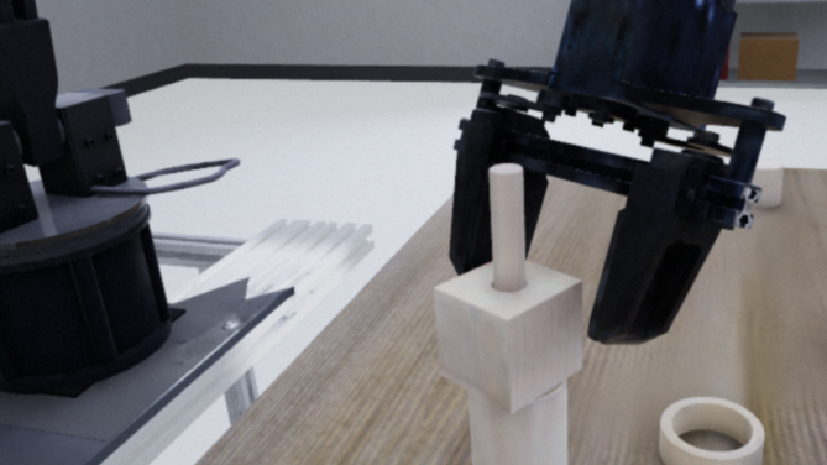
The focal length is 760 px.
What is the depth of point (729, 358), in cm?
39.0
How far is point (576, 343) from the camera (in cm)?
21.8
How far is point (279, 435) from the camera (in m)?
0.34
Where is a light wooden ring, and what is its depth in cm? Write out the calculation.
Location: (707, 414)
Edge pixels: (660, 439), (763, 445)
Size in pixels = √((763 − 660)² + (445 − 439)²) = 103 px
Real size ≈ 4.1 cm
Depth = focal length × real size / size in pixels = 760 × 4.1 / 103 = 30.3 cm
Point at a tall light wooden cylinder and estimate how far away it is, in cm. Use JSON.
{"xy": [511, 450], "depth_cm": 21.5}
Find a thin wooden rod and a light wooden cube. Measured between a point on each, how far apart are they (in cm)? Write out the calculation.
Thin wooden rod: at (508, 192), depth ≈ 19.5 cm
Light wooden cube: at (508, 358), depth ≈ 19.7 cm
Difference in the image plane ≈ 4.3 cm
Depth difference = 19.7 − 19.5 = 0.2 cm
Straight-line distance = √(difference in the image plane² + depth difference²) = √(4.3² + 0.2²) = 4.3 cm
